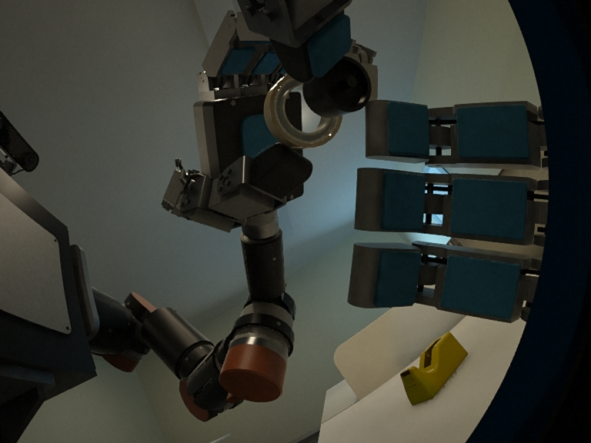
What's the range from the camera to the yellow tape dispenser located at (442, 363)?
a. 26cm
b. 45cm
b. 45cm
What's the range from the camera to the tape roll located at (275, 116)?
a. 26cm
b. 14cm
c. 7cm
b. 14cm
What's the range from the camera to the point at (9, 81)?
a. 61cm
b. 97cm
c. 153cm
b. 97cm
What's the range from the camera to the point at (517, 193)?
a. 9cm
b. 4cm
a. 9cm
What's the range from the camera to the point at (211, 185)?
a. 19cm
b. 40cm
a. 19cm
